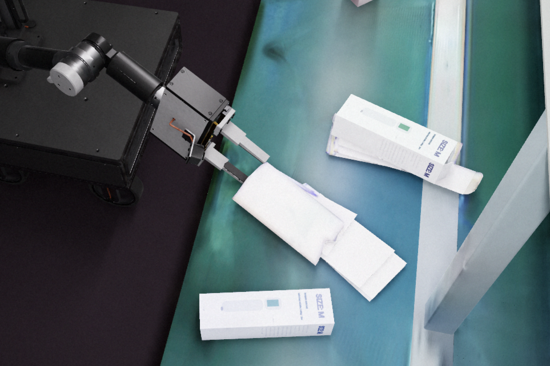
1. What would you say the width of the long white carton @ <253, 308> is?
around 65 mm
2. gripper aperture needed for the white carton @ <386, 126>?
around 70 mm
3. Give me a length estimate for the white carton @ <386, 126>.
around 233 mm
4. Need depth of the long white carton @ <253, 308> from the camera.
around 841 mm
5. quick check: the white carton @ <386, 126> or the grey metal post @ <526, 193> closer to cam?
the grey metal post
